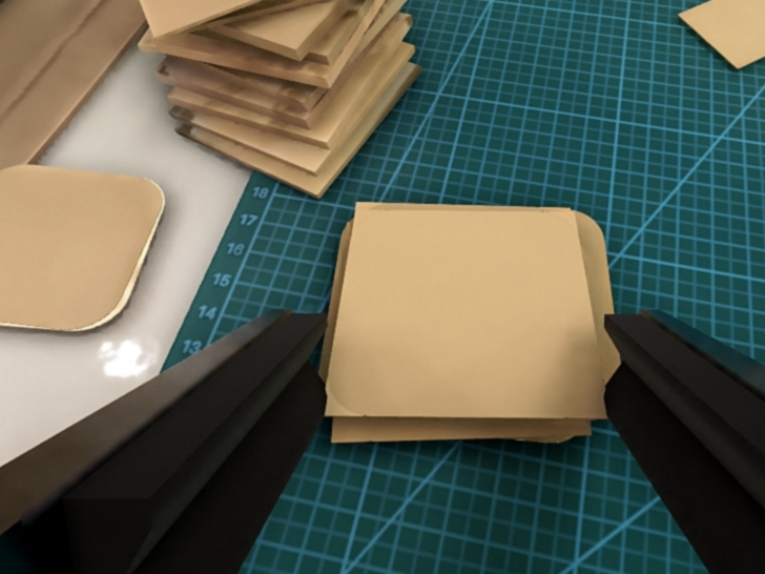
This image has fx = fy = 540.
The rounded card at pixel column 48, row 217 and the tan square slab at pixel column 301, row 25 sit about 9.3 cm from each other.
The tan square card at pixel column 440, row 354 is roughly 5.9 cm across.
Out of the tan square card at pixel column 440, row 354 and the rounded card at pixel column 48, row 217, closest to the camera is the tan square card.
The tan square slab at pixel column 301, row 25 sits 14.8 cm from the camera.
